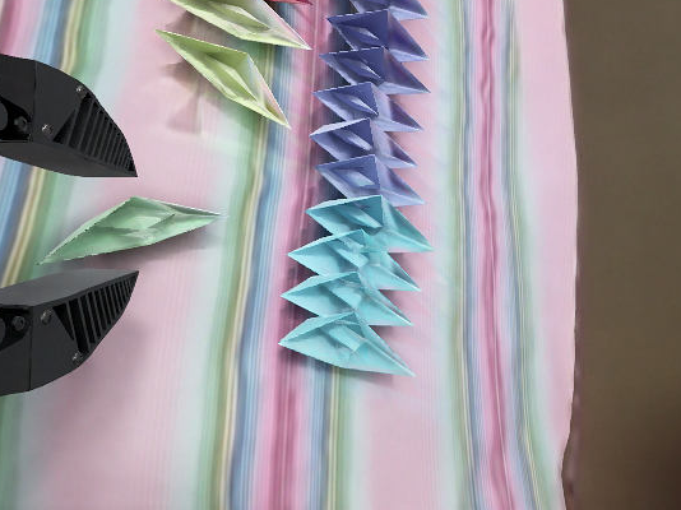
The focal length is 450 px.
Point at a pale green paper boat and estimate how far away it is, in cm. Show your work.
Location: (236, 84)
Endpoints: (215, 86), (245, 52)
Size in pixels = sqrt((245 - 215)^2 + (86 - 52)^2) = 45 px
Physical size: about 2.6 cm
Depth = focal length * physical size / size in pixels = 450 * 2.6 / 45 = 26.0 cm
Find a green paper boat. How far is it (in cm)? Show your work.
Location: (133, 216)
Endpoints: (125, 200), (134, 247)
Size in pixels = sqrt((134 - 125)^2 + (247 - 200)^2) = 48 px
Physical size: about 2.3 cm
Depth = focal length * physical size / size in pixels = 450 * 2.3 / 48 = 21.6 cm
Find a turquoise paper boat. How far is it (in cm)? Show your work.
Location: (332, 338)
Endpoints: (345, 368), (353, 312)
Size in pixels = sqrt((353 - 345)^2 + (368 - 312)^2) = 57 px
Physical size: about 3.1 cm
Depth = focal length * physical size / size in pixels = 450 * 3.1 / 57 = 24.5 cm
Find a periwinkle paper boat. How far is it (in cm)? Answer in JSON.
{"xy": [388, 73], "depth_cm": 30.5}
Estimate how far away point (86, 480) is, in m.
0.199
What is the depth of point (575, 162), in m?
0.418
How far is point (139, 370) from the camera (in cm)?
21.7
